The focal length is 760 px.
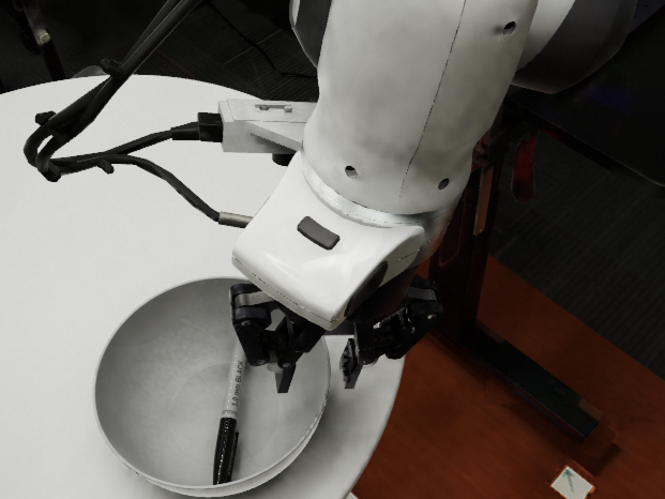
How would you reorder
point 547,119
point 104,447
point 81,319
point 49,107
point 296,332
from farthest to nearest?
1. point 49,107
2. point 547,119
3. point 81,319
4. point 104,447
5. point 296,332

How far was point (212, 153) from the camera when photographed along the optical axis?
78.0cm

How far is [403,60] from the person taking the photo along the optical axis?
0.996ft

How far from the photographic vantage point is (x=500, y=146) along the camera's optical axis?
0.839 metres

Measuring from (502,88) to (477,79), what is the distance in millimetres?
22

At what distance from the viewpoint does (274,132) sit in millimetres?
449

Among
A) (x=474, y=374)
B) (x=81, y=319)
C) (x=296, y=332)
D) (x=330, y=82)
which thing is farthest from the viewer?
(x=474, y=374)

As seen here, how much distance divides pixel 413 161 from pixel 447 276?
3.114 ft

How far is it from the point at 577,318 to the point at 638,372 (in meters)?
0.150

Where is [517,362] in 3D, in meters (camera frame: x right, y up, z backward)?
(0.335, -0.204, -1.379)

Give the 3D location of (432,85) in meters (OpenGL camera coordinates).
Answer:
(0.040, 0.066, -0.308)

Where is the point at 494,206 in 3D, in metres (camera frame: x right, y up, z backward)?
(0.239, 0.064, -1.128)

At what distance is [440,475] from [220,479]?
84.3cm

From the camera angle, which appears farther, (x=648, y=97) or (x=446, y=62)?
(x=648, y=97)

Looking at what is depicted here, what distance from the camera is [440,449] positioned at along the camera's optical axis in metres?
1.342

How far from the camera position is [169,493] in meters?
0.567

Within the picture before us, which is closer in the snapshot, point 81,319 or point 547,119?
point 81,319

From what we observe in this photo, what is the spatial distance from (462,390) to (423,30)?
3.890 ft

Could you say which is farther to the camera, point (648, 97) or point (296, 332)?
point (648, 97)

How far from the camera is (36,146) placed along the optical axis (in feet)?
1.132

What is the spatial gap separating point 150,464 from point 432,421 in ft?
2.903

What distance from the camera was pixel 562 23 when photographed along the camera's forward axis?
0.383 metres

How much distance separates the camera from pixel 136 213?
734 millimetres
